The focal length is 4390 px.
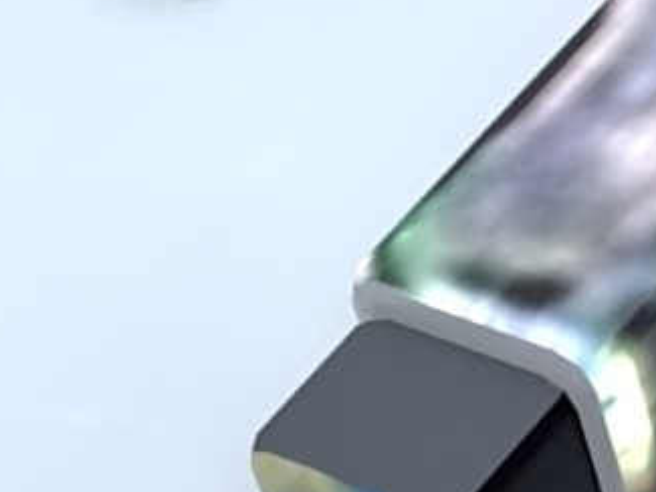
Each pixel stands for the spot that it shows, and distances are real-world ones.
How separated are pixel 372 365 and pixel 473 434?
0.02 meters

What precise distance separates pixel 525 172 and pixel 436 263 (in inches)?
0.66

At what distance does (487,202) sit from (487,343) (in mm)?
21

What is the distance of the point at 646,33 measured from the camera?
0.52 metres

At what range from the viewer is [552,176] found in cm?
50.8

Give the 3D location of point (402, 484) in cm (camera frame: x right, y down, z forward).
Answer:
(0.8, 2.6, 48.3)

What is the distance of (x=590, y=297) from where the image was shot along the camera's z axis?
0.49 m

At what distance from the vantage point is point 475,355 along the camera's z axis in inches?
19.51

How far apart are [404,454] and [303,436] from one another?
0.51 inches

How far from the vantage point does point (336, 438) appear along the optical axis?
0.49m

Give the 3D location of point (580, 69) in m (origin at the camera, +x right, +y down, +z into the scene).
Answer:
(0.030, -0.021, 0.521)

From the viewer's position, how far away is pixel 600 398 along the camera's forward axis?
48.9cm

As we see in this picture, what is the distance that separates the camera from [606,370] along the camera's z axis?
1.601ft

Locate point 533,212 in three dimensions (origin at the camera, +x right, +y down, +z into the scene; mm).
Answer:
(24, -4, 504)

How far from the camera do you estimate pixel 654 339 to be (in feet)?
1.62

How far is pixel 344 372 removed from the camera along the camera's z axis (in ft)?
1.64

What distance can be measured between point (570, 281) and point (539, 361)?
0.01 meters

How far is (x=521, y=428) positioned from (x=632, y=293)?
0.067 ft
